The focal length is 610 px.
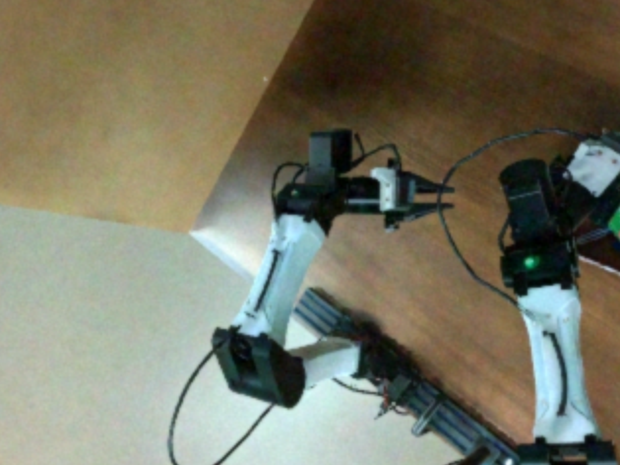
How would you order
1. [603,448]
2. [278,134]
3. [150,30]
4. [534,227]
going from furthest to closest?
[278,134], [150,30], [534,227], [603,448]

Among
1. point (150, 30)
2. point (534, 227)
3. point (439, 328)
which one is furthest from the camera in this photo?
point (439, 328)

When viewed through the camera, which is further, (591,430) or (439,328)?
(439,328)

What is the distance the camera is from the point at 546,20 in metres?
1.110

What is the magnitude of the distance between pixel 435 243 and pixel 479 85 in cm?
29.8

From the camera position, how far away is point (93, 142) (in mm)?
1077

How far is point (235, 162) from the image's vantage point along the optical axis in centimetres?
139.7

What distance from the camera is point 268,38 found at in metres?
1.299

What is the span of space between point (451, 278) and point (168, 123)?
24.37 inches

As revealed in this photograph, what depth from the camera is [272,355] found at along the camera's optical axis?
75.0 cm

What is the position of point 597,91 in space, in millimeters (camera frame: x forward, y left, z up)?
(1055, -475, 233)

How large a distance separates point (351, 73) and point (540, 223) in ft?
2.090

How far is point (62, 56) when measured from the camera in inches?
37.01

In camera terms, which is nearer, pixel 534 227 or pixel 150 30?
pixel 534 227

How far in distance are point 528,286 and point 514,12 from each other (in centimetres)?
60.9

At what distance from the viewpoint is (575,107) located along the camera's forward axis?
1068 millimetres

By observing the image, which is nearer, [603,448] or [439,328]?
[603,448]

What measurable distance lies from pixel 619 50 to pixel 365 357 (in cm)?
65.6

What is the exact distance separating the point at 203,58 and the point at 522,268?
736 mm

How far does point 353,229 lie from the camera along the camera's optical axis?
123.6cm

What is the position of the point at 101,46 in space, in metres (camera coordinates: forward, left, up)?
(0.987, 0.340, 0.302)

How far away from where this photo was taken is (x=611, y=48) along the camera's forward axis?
1054mm

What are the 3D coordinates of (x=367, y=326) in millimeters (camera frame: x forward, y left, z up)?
(1196, -110, -184)
